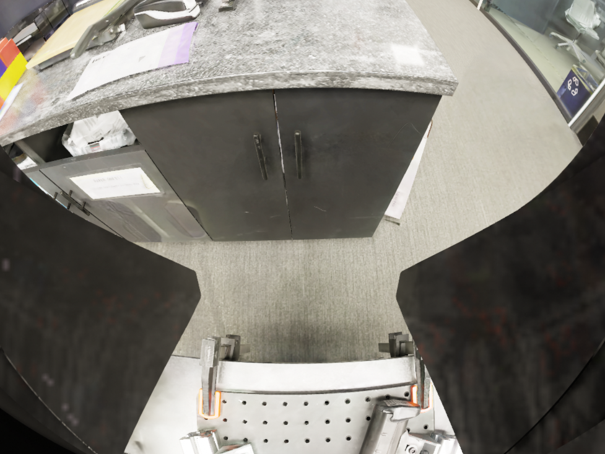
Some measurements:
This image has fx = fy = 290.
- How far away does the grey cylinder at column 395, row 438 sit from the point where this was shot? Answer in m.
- The camera is 0.25 m from the grey cylinder at column 395, row 438.
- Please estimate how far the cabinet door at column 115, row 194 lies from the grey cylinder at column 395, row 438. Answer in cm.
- About 89 cm apart.
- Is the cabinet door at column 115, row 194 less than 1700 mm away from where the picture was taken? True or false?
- True.
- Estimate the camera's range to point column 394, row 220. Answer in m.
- The depth is 1.25 m.
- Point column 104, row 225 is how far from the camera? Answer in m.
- 0.95 m from the camera.
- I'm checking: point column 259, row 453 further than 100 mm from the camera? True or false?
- True.
